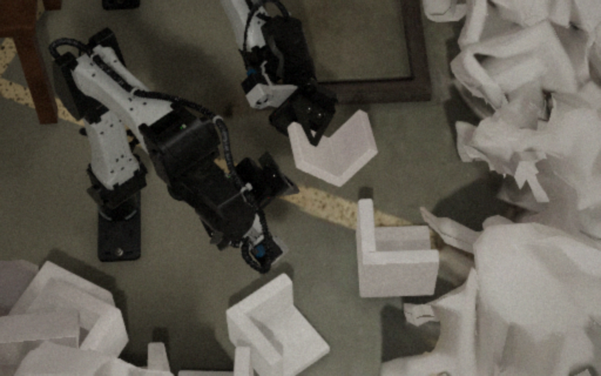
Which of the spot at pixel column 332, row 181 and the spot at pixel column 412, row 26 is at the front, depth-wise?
The spot at pixel column 332, row 181.

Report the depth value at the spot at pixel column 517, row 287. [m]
1.96m.

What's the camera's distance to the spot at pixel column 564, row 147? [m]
2.14m.

